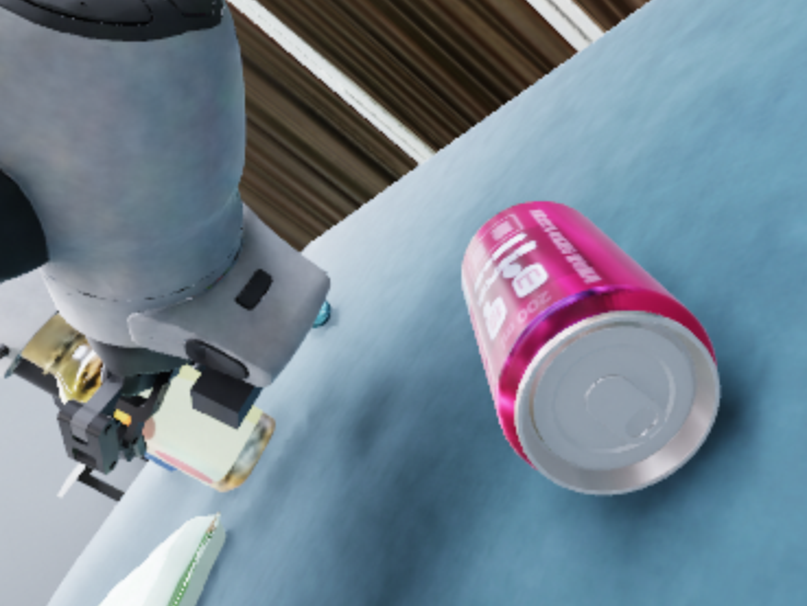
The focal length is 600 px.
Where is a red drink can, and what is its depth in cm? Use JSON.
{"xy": [550, 359], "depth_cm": 13.4}
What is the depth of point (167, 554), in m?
0.374
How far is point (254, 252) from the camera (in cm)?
29.3
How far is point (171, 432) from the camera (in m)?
0.430
